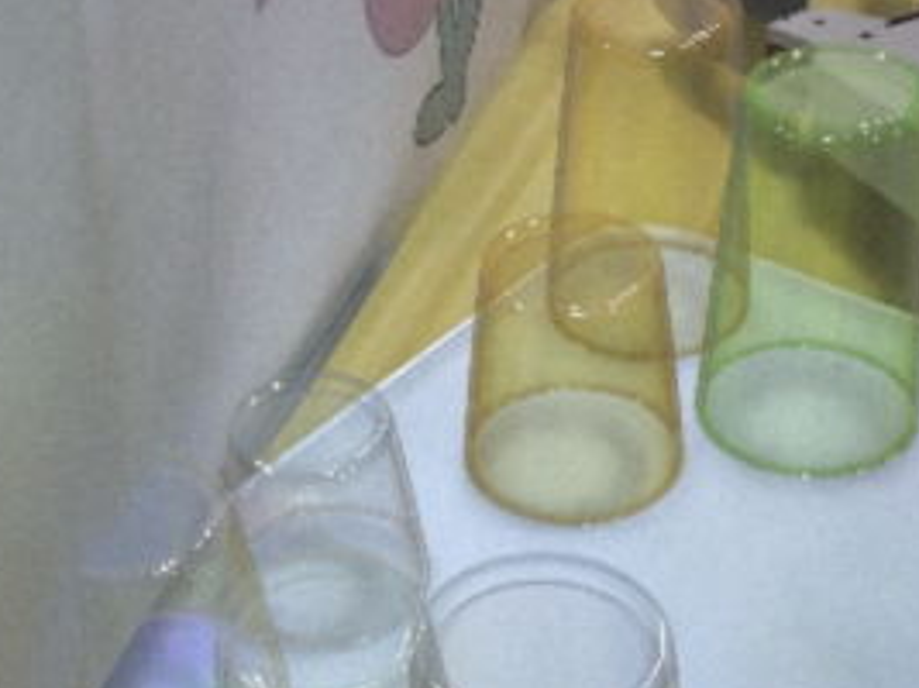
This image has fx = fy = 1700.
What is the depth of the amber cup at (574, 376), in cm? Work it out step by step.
True size ~ 11.4 cm
Edges: (574, 210), (574, 526)
Size in the image = 526 - 210 = 316 px
Depth = focal length * true size / size in the image = 1700 * 11.4 / 316 = 61.3 cm
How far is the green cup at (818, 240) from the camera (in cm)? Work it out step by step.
True size ~ 15.3 cm
Edges: (803, 477), (831, 44)
Size in the image = sqrt((831 - 803)**2 + (477 - 44)**2) = 434 px
Depth = focal length * true size / size in the image = 1700 * 15.3 / 434 = 59.9 cm
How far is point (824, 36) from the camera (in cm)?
73.1
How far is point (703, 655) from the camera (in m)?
0.56
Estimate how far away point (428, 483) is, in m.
0.65
